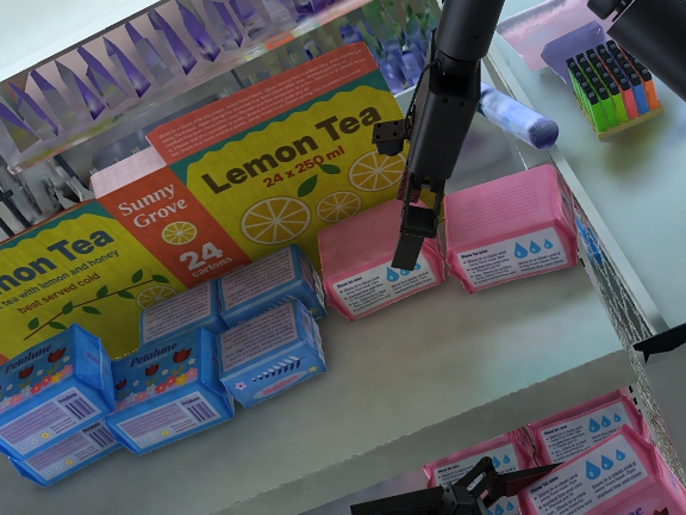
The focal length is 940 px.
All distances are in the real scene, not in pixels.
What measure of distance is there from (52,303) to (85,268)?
77 millimetres

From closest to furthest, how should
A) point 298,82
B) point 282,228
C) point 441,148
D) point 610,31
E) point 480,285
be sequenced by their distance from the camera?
1. point 610,31
2. point 441,148
3. point 298,82
4. point 480,285
5. point 282,228

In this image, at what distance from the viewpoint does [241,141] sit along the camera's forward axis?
3.446ft

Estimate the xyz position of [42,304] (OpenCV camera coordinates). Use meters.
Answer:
(-0.381, 0.060, 1.197)

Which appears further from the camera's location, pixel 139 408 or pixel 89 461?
pixel 89 461

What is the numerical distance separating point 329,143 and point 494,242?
21.9 centimetres

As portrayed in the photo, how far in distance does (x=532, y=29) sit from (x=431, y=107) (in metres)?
0.461

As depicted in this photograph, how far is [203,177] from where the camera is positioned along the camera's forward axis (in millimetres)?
1083

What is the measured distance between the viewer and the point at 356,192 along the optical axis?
1158 millimetres

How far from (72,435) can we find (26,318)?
16.8 cm

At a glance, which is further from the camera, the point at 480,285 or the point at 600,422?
the point at 600,422

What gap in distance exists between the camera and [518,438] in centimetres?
129.9

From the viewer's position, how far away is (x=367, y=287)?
1.126 m

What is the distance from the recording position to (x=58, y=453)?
116.7cm

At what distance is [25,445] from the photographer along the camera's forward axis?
1116 mm

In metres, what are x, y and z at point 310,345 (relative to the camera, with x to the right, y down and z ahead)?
(-0.038, 0.102, 1.096)

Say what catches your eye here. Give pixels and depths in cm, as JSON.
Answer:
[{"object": "pink pad pack", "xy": [542, 239], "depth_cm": 103.9}, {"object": "white shelf structure", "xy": [680, 391], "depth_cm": 89.1}, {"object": "stacked blue pack", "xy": [79, 384], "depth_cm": 108.1}, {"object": "green lighter", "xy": [613, 87], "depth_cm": 107.4}]

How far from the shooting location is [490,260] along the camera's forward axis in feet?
3.492
